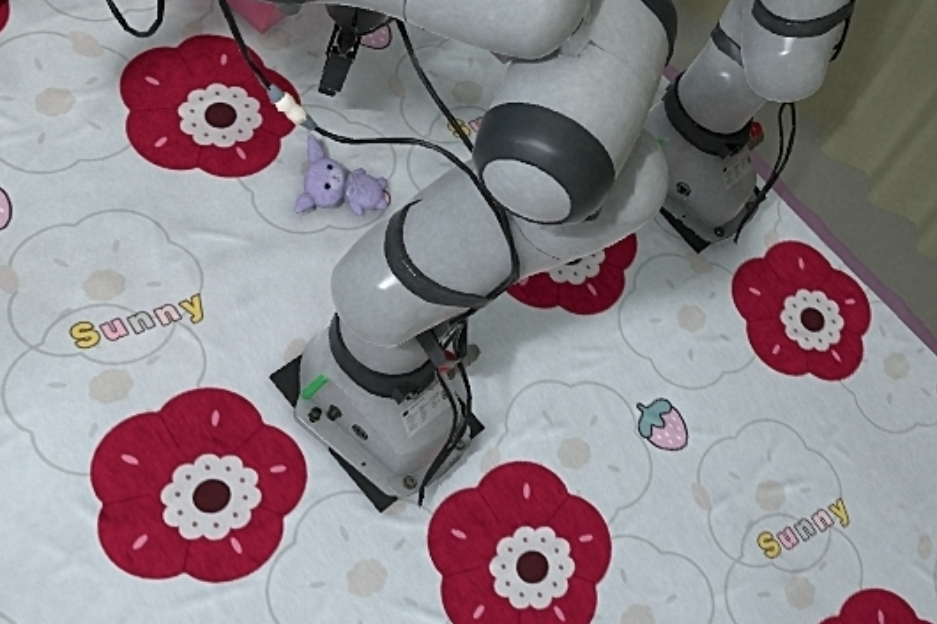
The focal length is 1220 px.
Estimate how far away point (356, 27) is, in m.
1.421
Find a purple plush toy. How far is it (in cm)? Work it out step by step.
Location: (359, 195)
Endpoints: (306, 174), (383, 189)
Size in pixels = sqrt((383 - 306)**2 + (189 - 174)**2) = 78 px
Actual size ~ 10.3 cm
Depth = focal length * actual size / size in pixels = 1220 * 10.3 / 78 = 161.1 cm
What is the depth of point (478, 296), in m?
1.103
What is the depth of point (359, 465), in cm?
139.6
